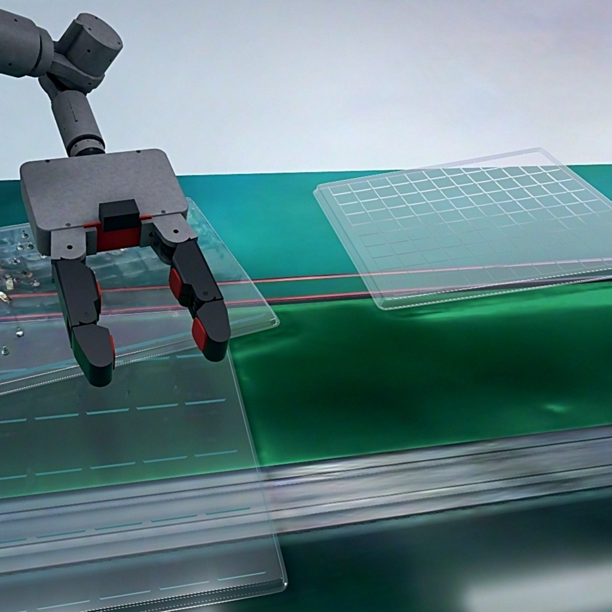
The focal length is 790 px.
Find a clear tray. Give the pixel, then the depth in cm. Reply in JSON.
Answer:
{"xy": [458, 256], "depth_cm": 109.7}

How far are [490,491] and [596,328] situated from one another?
1.088 ft

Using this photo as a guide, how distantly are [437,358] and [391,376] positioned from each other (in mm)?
71

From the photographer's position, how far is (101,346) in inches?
31.40

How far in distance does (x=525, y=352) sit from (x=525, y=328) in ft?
0.144

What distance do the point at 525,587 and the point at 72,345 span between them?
520 mm

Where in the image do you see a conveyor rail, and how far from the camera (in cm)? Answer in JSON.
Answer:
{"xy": [586, 460], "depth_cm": 90.0}

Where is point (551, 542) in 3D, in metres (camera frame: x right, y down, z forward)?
(0.257, 0.247, 0.825)

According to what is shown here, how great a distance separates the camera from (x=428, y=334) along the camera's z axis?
1012 millimetres

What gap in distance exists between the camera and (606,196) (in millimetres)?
1285

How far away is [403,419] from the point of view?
0.911 m

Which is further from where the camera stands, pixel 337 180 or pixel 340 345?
pixel 337 180

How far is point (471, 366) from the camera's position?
0.984 meters

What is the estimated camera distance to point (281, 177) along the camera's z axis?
1.202 metres

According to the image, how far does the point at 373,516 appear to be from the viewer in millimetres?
812

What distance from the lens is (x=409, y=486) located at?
0.844 meters

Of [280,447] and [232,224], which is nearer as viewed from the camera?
[280,447]

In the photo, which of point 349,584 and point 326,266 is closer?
point 349,584

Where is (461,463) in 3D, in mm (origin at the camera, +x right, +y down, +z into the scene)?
(171, 174, 873)
